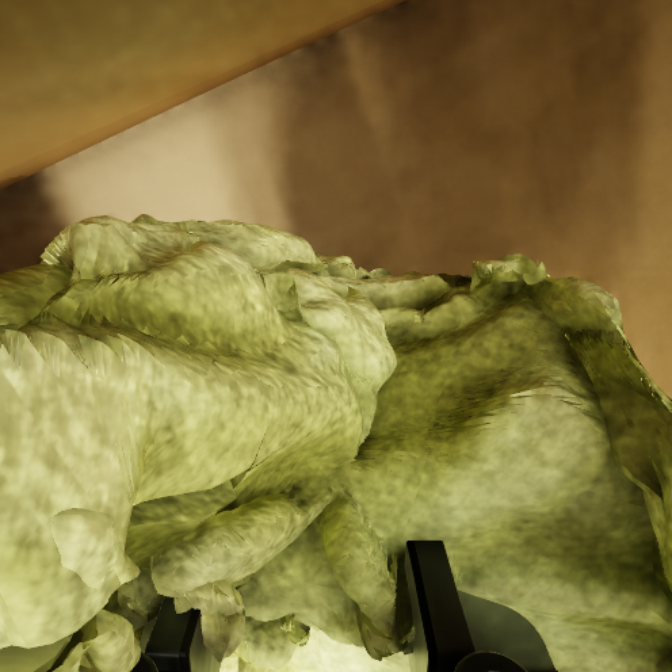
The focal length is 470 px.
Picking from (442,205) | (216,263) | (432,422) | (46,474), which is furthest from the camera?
(442,205)

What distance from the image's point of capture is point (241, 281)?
2.88 inches

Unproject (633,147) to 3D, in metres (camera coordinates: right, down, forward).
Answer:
(0.106, -0.067, 0.168)

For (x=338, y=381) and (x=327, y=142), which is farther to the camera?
(x=327, y=142)

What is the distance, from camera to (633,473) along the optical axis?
7.8cm

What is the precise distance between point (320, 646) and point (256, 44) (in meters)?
0.125

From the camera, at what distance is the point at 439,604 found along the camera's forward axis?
0.254ft

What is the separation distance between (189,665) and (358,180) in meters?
0.149

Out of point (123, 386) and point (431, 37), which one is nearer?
point (123, 386)

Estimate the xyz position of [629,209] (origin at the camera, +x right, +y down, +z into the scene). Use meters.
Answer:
(0.110, -0.048, 0.178)

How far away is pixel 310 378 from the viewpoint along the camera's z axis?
0.257 feet

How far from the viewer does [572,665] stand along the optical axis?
0.098 metres

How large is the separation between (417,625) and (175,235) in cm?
7.7

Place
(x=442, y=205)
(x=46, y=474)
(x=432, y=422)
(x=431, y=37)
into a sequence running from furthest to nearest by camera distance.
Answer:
(x=442, y=205) → (x=431, y=37) → (x=432, y=422) → (x=46, y=474)

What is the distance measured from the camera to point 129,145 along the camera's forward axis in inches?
6.38

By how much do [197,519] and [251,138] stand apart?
0.134m

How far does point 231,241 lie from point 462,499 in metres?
0.065

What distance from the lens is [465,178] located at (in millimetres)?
172

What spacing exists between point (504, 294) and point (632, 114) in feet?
0.376

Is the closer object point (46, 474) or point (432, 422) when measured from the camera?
point (46, 474)

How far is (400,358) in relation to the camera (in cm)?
9.7

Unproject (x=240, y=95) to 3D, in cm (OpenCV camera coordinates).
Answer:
(-3.2, -8.0, 15.8)

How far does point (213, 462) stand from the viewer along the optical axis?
65 mm
